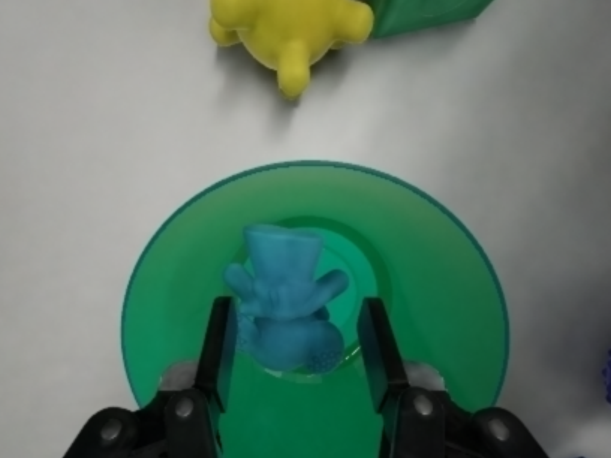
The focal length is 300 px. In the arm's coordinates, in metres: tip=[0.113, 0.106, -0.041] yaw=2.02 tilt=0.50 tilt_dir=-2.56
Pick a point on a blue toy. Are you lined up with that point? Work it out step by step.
Blue toy: at (301, 300)
Where the gripper would land: (298, 282)
Gap right in the picture ≈ 0.002 m
Gap up in the picture ≈ -0.010 m
Picture right, in the arm's axes = (cos(yaw), sin(yaw)) = (cos(2.02), sin(2.02)) = (-0.434, 0.901)
Picture up, in the arm's axes = (-sin(yaw), cos(yaw)) = (-0.901, -0.434)
Move = gap right · picture right + gap up · picture up = 0.002 · (-0.434, 0.901) + (-0.010) · (-0.901, -0.434) = (0.008, 0.006) m
Goal = tip + move = (0.113, 0.106) + (0.008, 0.006) = (0.121, 0.112) m
Distance to move = √(0.008² + 0.006²) = 0.010 m
Lined up (within 0.02 m)? 0.010 < 0.02, so yes
